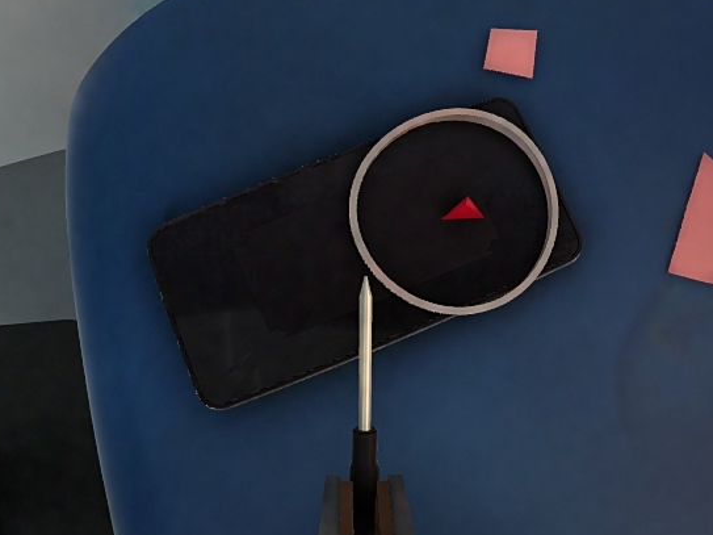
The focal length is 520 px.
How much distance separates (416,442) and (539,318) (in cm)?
7.2

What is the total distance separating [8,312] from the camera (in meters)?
0.96

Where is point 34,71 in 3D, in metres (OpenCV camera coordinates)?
(-0.535, -0.326, 0.718)

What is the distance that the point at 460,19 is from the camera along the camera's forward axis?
0.23m

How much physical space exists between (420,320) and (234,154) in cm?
10.6

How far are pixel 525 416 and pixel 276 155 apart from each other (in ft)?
0.50

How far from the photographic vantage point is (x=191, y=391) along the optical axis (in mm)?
209

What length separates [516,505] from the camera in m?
0.20

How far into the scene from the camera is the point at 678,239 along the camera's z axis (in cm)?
21.2

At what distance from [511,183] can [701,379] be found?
132 millimetres

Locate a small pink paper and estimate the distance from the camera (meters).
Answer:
(512, 50), 0.219 meters

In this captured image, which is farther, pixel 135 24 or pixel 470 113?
pixel 135 24

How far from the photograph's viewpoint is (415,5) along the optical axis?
0.23 metres

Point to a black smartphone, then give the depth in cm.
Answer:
[293, 271], 19.6 cm

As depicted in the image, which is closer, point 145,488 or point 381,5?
point 145,488

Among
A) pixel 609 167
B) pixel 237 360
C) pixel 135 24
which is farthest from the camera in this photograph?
pixel 135 24

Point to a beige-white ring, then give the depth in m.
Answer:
(503,126), 0.202 m

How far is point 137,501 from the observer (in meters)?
0.20

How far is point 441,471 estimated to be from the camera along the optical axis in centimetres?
20.2

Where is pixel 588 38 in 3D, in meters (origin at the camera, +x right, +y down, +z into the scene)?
(0.115, -0.112, 0.224)
